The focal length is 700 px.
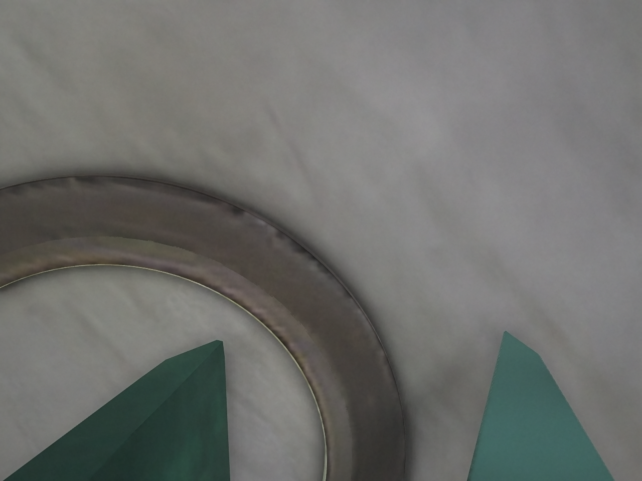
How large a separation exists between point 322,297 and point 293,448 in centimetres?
3.1

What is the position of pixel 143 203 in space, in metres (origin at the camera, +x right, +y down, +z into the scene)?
(-0.028, -0.006, 0.112)

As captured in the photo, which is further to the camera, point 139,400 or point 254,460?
point 254,460

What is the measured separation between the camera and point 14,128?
112mm

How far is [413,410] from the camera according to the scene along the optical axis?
129 millimetres

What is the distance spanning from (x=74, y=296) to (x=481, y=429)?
7.6 cm

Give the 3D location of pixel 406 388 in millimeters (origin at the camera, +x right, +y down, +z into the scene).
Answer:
(16, 27, 128)

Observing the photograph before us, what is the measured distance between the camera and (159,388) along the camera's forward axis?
0.275 feet

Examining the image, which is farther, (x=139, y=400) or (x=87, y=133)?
(x=87, y=133)

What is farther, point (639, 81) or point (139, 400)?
point (639, 81)

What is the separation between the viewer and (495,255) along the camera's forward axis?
122 mm

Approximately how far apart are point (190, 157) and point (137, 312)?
2.9 centimetres

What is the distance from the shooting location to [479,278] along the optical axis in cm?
12.3

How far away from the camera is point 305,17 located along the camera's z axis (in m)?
0.11

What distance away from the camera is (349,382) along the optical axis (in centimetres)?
12.3

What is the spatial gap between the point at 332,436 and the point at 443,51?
0.07 m

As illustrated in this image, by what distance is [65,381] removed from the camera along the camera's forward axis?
0.12m
